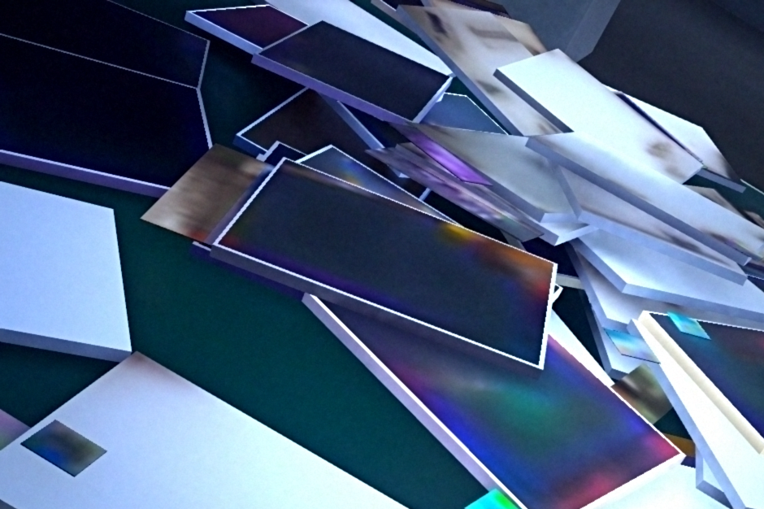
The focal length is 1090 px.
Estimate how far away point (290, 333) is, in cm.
20.6
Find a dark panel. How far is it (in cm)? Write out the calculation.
Pixel: (483, 274)
Opposite edges: (178, 180), (550, 321)
Apparent size = sqrt((550 - 178)^2 + (321 - 180)^2) = 398 px
Actual size ≈ 7.7 cm
Depth = focal length * actual size / apparent size = 1090 * 7.7 / 398 = 21.1 cm
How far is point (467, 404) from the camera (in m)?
0.191
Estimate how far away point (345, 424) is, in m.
0.192
